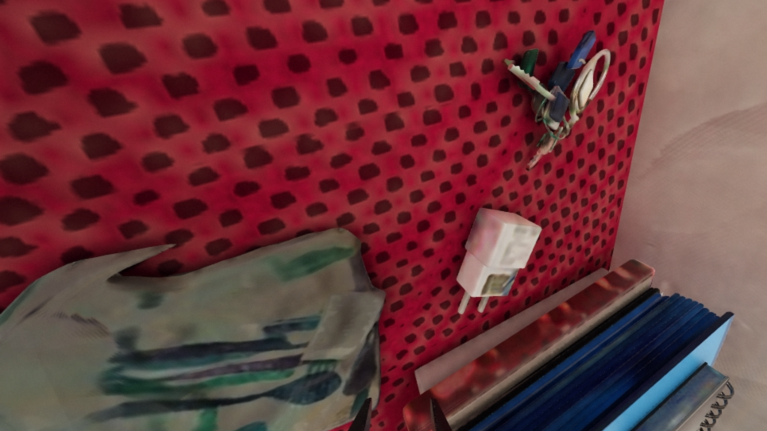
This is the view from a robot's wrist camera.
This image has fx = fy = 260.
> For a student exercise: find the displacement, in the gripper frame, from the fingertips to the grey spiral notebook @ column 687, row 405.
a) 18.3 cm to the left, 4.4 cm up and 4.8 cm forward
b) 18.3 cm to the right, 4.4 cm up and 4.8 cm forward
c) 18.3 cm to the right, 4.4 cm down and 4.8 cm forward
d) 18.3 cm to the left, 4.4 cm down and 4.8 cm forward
c
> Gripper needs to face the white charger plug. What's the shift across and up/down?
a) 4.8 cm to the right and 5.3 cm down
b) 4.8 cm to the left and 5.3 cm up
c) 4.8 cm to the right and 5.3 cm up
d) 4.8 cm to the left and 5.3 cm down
c
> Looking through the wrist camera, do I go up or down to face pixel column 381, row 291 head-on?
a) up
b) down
a
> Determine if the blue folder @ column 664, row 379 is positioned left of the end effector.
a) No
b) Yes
a
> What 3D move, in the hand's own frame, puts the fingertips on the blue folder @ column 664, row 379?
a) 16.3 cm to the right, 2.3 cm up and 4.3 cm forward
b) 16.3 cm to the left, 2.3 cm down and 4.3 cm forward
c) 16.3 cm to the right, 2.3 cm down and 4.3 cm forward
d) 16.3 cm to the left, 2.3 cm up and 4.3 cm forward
c
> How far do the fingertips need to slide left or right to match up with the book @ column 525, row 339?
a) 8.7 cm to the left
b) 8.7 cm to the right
b
